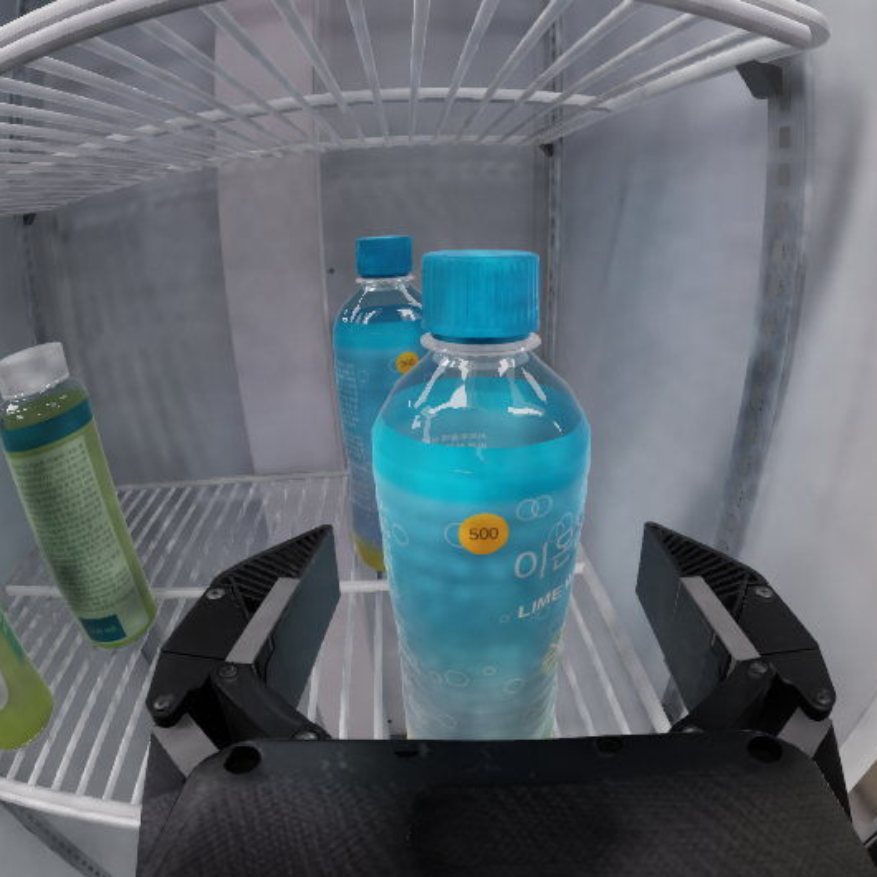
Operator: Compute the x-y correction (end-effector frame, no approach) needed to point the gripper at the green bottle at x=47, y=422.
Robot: 21.1 cm left, then 4.1 cm up.
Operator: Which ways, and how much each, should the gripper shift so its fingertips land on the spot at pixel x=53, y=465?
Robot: 21.3 cm left, then 1.8 cm up, then 2.8 cm forward.
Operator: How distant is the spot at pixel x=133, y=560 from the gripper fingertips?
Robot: 22.0 cm.
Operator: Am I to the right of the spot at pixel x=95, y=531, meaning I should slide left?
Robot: Yes.
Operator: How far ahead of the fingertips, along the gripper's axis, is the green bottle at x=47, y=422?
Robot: 2.7 cm.
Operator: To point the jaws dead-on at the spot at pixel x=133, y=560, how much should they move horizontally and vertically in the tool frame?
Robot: 20.4 cm left, then 5.1 cm down.
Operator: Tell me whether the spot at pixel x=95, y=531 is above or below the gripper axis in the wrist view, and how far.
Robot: 2.3 cm down.
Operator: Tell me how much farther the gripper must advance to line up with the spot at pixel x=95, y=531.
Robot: 4.3 cm.
